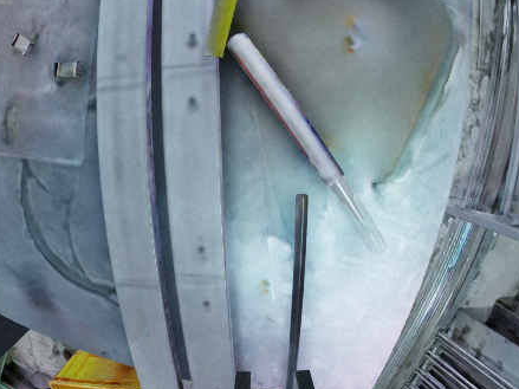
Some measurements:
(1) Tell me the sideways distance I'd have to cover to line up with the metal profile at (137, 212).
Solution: left: 6.3 centimeters
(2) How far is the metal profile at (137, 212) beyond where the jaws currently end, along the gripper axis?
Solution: approx. 3.1 centimeters
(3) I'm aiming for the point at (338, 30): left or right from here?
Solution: right
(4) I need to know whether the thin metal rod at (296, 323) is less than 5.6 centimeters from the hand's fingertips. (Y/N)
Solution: Y
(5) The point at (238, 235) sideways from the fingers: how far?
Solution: left: 1.6 centimeters
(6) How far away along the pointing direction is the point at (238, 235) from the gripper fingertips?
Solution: approx. 4.2 centimeters
